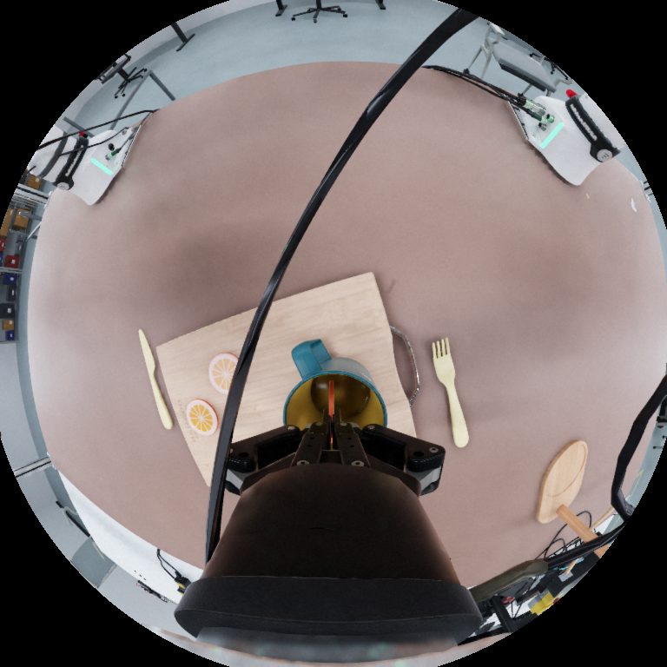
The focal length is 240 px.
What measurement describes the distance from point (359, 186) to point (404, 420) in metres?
0.307

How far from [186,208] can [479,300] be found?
0.461m

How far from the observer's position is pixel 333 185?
28.4 cm

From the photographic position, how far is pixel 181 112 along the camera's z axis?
0.991 ft

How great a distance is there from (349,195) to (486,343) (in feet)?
0.877

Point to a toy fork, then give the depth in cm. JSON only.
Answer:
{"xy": [459, 435], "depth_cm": 27.2}

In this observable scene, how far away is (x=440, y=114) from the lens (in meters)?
0.263

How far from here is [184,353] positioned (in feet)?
0.947

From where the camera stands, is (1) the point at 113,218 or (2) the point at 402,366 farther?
(1) the point at 113,218

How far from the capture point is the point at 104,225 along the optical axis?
32.4 cm

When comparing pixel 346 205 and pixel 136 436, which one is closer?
pixel 346 205

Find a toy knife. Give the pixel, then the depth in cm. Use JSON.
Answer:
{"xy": [146, 353], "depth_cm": 31.3}

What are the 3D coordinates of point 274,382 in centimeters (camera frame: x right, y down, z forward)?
(-7.1, 5.9, 27.9)

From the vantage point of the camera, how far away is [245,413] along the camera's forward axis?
28.4 cm

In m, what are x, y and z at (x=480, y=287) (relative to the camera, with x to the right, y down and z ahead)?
(0.194, -0.061, 0.273)

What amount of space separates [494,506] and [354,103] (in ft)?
2.418

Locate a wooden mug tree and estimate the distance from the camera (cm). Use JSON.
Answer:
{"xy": [558, 479], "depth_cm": 25.5}

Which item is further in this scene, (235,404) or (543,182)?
(543,182)

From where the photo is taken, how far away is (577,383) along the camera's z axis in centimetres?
25.9

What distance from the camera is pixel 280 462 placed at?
109 millimetres
